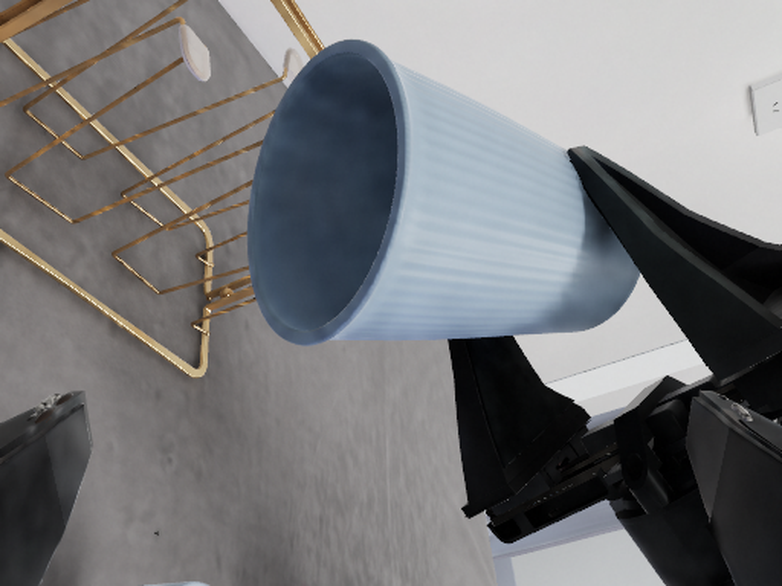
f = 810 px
Distance, please: fingertips to the gold cup holder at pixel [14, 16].
approximately 35.3 cm
How big is the sideways gap from the hand to pixel [573, 318], and which way?
right by 5.9 cm
How far do I need to slide sideways to line up with pixel [405, 124]?
right by 0.4 cm
Is moving up or moving down in the wrist cam view what aims the gripper at pixel [405, 124]?
up
